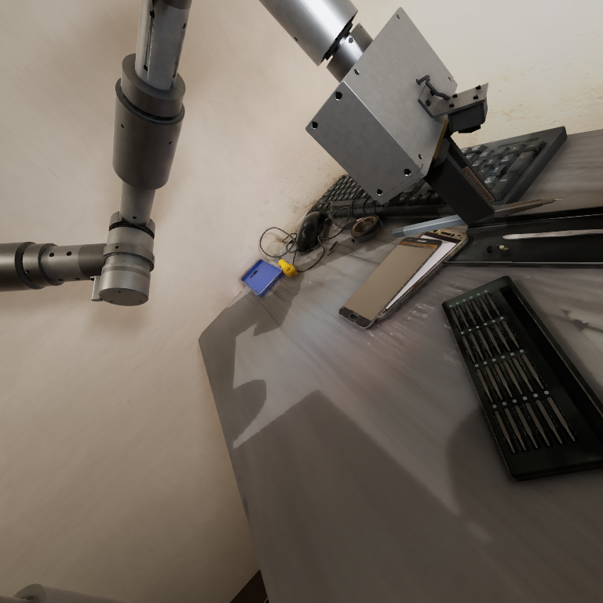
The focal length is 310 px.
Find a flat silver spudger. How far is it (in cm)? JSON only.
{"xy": [554, 235], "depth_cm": 28.6}
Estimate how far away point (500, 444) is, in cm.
20.2
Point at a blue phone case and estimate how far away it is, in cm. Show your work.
Location: (261, 286)
Edge pixels: (250, 289), (273, 264)
Apparent span = sqrt((273 - 250)^2 + (289 - 264)^2) = 34 px
Physical span ≈ 7.2 cm
Depth = focal length * physical span / apparent span = 310 * 7.2 / 34 = 65.6 cm
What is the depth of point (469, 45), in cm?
45.3
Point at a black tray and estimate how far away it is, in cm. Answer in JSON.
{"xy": [526, 255], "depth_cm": 29.3}
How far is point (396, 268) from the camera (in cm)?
38.9
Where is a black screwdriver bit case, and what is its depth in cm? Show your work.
Location: (495, 319)
Edge pixels: (492, 281), (570, 473)
Apparent span = sqrt((570 - 492)^2 + (473 - 281)^2) = 207 px
Physical span ≈ 15.7 cm
Depth = focal length * physical span / apparent span = 310 * 15.7 / 207 = 23.5 cm
